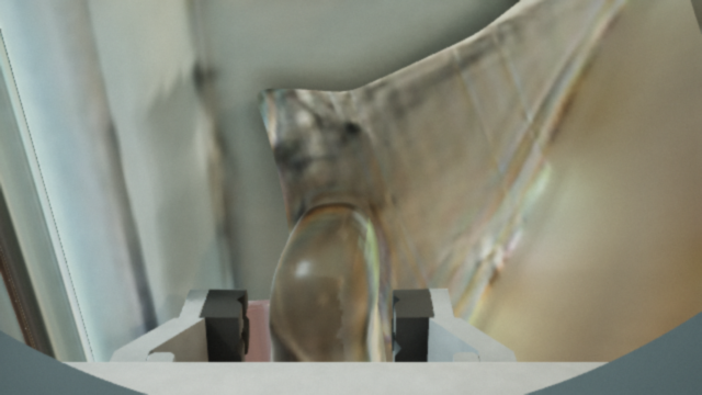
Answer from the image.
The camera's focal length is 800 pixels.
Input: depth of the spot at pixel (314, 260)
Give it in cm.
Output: Approx. 19.9 cm.
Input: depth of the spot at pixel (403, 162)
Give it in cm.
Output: Approx. 22.0 cm.
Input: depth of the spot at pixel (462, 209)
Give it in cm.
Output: Approx. 21.6 cm.
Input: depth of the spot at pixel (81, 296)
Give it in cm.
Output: Approx. 19.8 cm.
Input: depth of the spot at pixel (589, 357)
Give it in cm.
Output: Approx. 23.1 cm.
